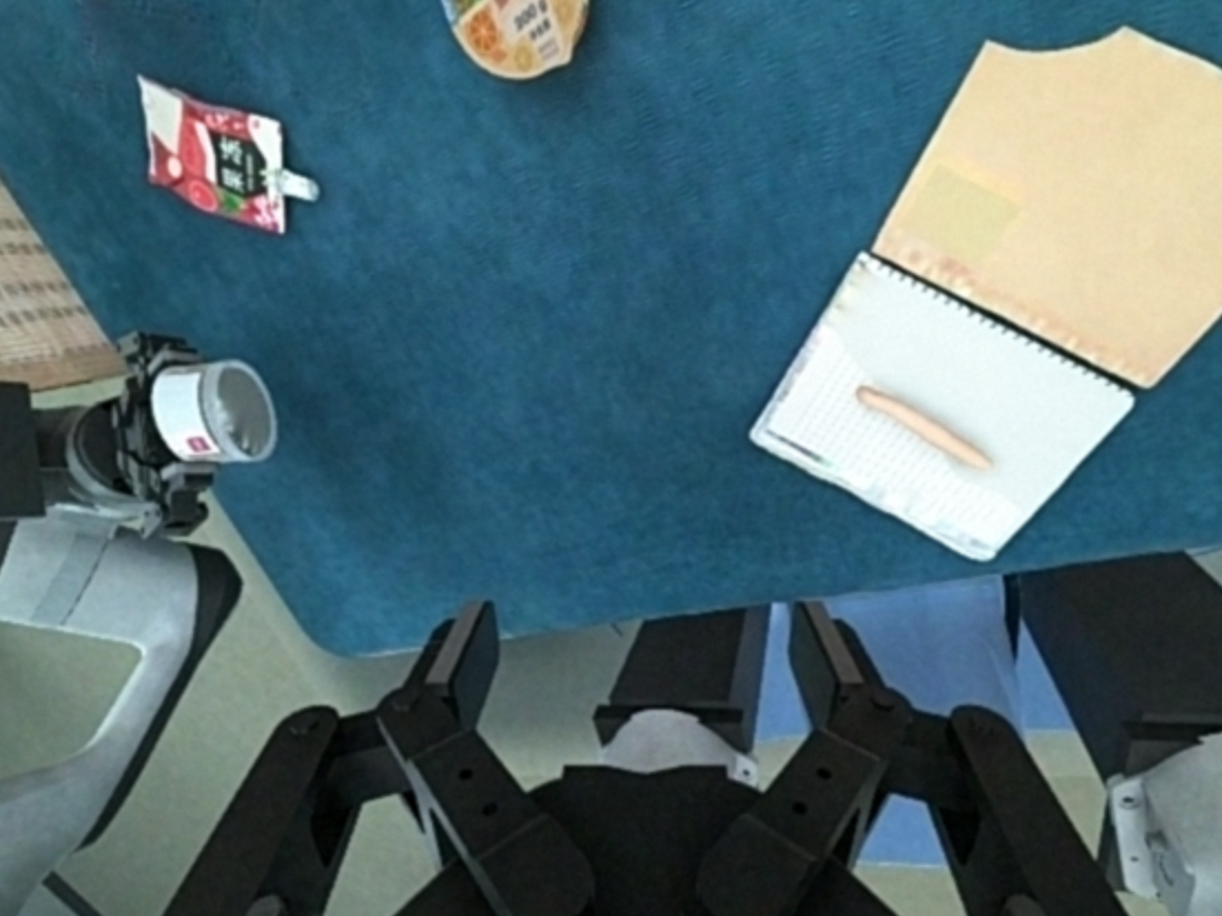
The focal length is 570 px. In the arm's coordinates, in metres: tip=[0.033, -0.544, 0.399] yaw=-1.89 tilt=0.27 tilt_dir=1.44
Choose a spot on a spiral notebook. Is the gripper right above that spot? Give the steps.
Spiral notebook: at (1054, 227)
Spot straight below the gripper: (754, 370)
Gap right in the picture ≈ 0.175 m
Gap up in the picture ≈ 0.099 m
Picture right, in the arm's axes = (cos(yaw), sin(yaw)) = (cos(-1.89), sin(-1.89)) = (-0.314, -0.949)
Picture up, in the arm's axes = (-sin(yaw), cos(yaw)) = (0.949, -0.314)
Move = gap right × picture right + gap up × picture up = 0.175 × (-0.314, -0.949) + 0.099 × (0.949, -0.314) = (0.039, -0.197) m
New position = tip + move = (0.033, -0.544) + (0.039, -0.197) = (0.072, -0.741) m
Length of the move = √(0.039² + (-0.197)²) = 0.201 m
Lined up (within 0.02 m)? 0.201 ≥ 0.02, so no
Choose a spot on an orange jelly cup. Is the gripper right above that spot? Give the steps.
Orange jelly cup: at (515, 29)
Spot straight below the gripper: (754, 370)
Gap right in the picture ≈ -0.151 m
Gap up in the picture ≈ 0.201 m
Picture right, in the arm's axes = (cos(yaw), sin(yaw)) = (cos(-1.89), sin(-1.89)) = (-0.314, -0.949)
Picture up, in the arm's axes = (-sin(yaw), cos(yaw)) = (0.949, -0.314)
Move = gap right × picture right + gap up × picture up = -0.151 × (-0.314, -0.949) + 0.201 × (0.949, -0.314) = (0.238, 0.080) m
New position = tip + move = (0.033, -0.544) + (0.238, 0.080) = (0.271, -0.464) m
Length of the move = √(0.238² + 0.080²) = 0.251 m
Lined up (within 0.02 m)? 0.251 ≥ 0.02, so no
